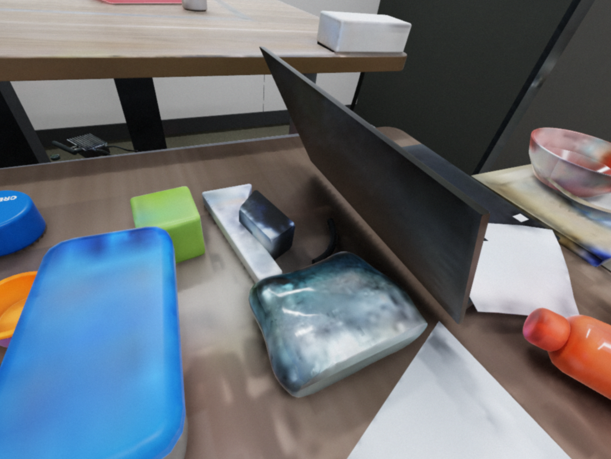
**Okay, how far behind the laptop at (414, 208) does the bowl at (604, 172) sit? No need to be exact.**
about 26 cm

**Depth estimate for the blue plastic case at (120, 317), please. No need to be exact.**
about 16 cm

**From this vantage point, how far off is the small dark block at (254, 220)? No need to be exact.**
about 28 cm

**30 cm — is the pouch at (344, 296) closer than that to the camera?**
yes

